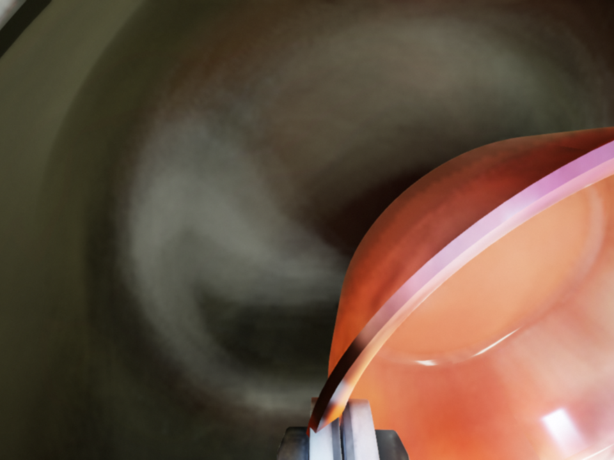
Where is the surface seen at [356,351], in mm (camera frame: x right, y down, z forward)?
(9, 23, 72)

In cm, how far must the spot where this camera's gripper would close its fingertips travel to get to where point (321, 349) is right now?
10.8

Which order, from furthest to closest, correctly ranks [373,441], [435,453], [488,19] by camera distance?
[435,453] > [488,19] > [373,441]

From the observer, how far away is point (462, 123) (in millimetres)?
150

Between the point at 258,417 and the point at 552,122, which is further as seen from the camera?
the point at 258,417

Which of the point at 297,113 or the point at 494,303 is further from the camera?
the point at 494,303

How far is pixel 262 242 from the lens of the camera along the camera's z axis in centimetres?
15.9

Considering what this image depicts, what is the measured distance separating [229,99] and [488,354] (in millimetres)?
155

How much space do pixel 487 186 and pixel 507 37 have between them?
0.282 feet

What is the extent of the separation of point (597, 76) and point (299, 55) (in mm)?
116

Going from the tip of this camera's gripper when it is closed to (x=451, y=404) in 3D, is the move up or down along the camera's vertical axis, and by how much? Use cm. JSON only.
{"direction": "down", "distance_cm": 2.7}

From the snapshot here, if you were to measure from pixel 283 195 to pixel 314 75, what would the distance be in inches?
1.76

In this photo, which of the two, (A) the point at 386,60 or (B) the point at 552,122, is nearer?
(A) the point at 386,60

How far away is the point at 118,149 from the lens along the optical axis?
0.117 metres

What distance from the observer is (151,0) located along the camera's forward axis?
8.3 cm

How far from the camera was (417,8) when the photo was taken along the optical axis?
0.402ft

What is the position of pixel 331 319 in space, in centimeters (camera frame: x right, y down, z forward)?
(1.2, 4.5, 19.3)

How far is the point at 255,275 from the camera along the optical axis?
167 millimetres

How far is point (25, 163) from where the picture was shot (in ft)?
0.223

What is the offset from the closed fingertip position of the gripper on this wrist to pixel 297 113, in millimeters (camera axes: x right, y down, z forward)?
(-11, -88, 35)

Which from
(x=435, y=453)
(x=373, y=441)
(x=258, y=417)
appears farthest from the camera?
(x=258, y=417)

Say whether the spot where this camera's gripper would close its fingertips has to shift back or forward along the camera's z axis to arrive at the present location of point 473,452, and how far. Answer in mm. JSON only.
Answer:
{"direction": "forward", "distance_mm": 57}

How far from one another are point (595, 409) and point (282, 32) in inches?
7.24

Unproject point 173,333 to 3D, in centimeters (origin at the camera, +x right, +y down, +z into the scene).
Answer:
(-5.8, 4.5, 16.9)

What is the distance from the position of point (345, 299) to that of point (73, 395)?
9.2cm

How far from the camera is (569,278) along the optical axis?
163mm

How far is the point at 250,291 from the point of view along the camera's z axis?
17.1cm
